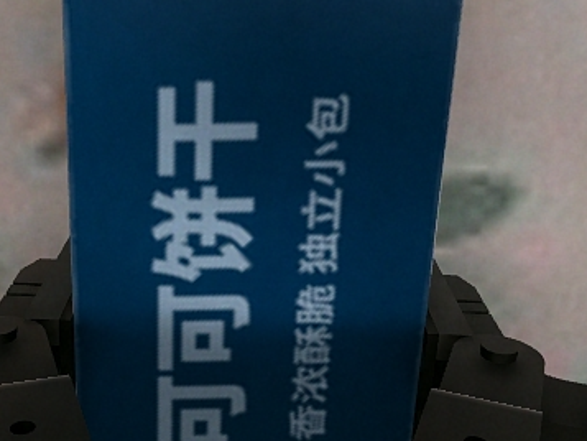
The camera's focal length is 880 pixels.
Prompt: Distance of the point at column 189, row 418 from the lens?
A: 25.6 cm
B: 12.9 cm
Response: B

Prompt: In this photo, does the point at column 94, row 7 lie less than 5 cm from the point the shot was taken from?
A: Yes
B: No
Response: B

Prompt: Work out how far the point at column 415, row 351 is from the point at column 189, row 418.
A: 0.7 cm
B: 3.4 cm
C: 1.1 cm
D: 2.0 cm
Response: B

Prompt: The point at column 94, row 7 from the point at column 69, row 40, distance?
Response: 0.5 cm

Prompt: What is the direct line distance between the point at column 198, row 255 and the point at column 135, row 224?
Response: 1.0 cm

Prompt: Judge whether the point at column 198, row 255 lies more than 29 cm away from the camera.
A: No
B: Yes
Response: A

Prompt: Taking 25 cm as the threshold, is the point at column 186, row 111 beyond it from the camera?
A: Yes
B: No
Response: B

